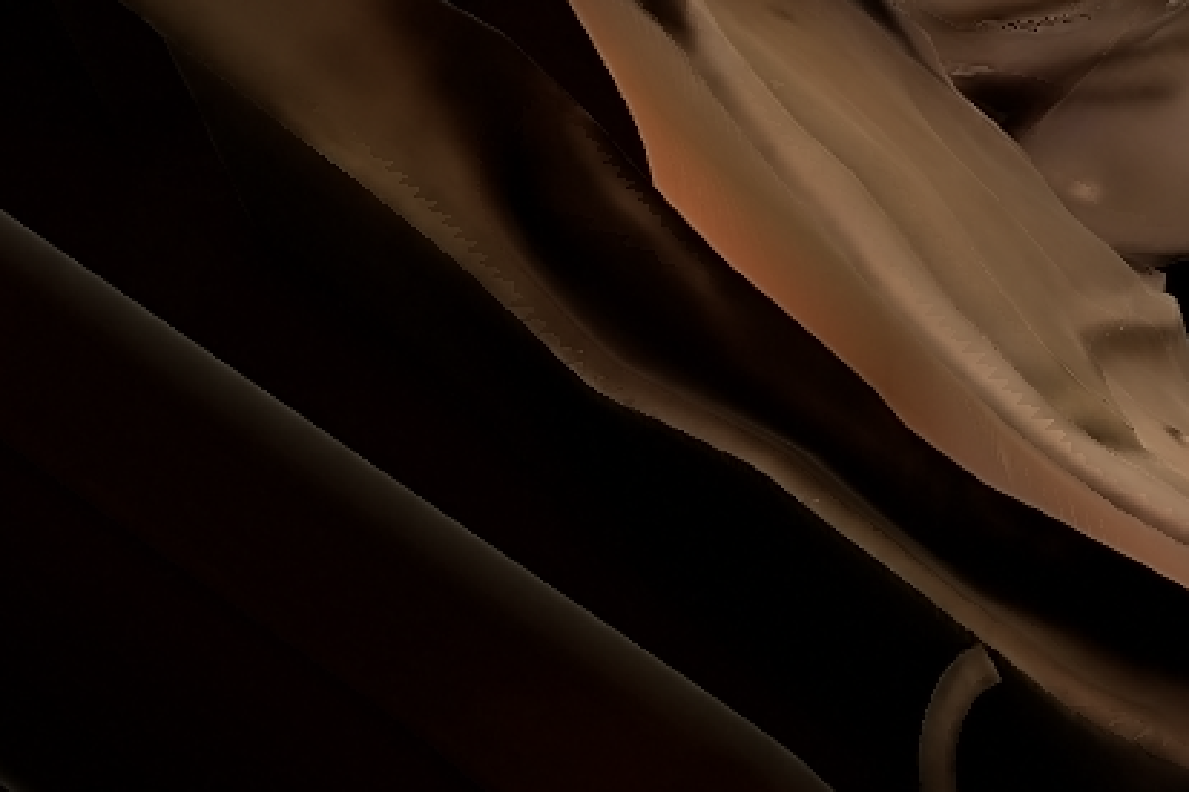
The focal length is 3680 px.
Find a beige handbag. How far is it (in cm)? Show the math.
Position in the image: (868, 340)
Edges: (573, 516), (973, 106)
Apparent span = √((973 − 573)² + (516 − 106)²) = 573 px
Real span ≈ 18.5 cm
Depth = focal length × real span ÷ apparent span = 3680 × 18.5 ÷ 573 = 118.8 cm
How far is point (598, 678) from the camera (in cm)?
97.7
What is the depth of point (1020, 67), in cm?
124.2
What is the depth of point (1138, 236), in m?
1.23
